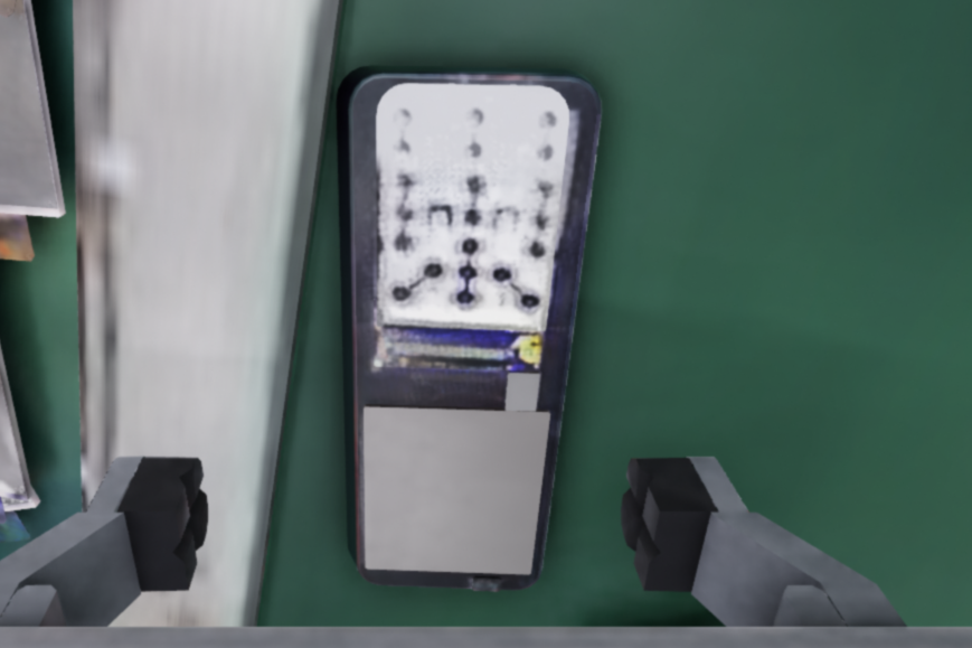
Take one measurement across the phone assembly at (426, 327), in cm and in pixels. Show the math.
Real size ≈ 5.0 cm
Endpoints: (342, 326), (573, 330)
Size in the image = √((573 - 342)² + (330 - 326)²) = 231 px
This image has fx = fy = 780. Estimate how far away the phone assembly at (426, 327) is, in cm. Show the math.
Distance = focal length × real size / size in the image = 780 × 5.0 / 231 = 16.9 cm
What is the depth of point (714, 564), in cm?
12.7
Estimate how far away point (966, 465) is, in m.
0.191
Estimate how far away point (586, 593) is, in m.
0.216
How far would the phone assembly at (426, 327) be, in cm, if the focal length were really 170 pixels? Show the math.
Distance = focal length × real size / size in the image = 170 × 5.0 / 231 = 3.7 cm
